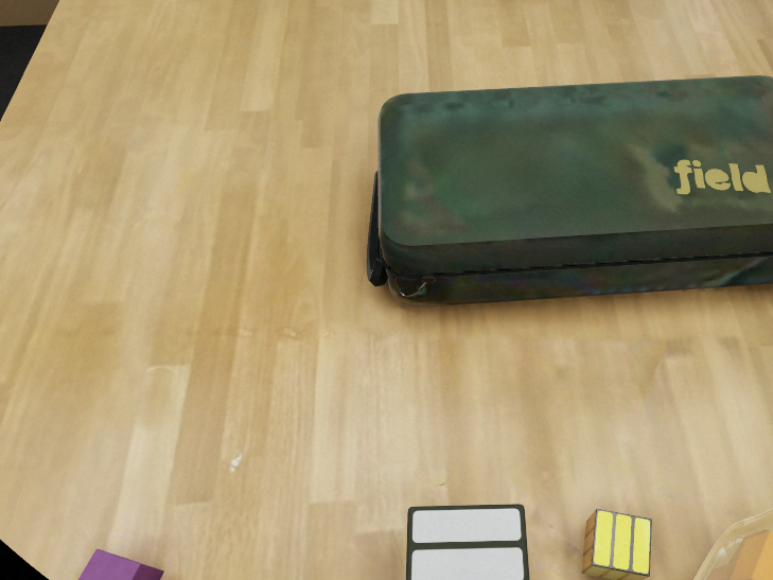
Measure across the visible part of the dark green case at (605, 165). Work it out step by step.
Physical size: about 14.7 cm
Opposite edges: (601, 83), (612, 294)
Size in pixels = sqrt((612 - 601)^2 + (294 - 83)^2) = 211 px
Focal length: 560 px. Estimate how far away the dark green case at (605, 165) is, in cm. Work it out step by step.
Depth = focal length * physical size / size in pixels = 560 * 14.7 / 211 = 39.0 cm
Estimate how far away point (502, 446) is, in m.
0.337
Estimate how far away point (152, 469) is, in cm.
33.0
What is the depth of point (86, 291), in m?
0.391
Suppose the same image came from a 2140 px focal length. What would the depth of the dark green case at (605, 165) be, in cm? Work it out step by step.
Depth = focal length * physical size / size in pixels = 2140 * 14.7 / 211 = 149.1 cm
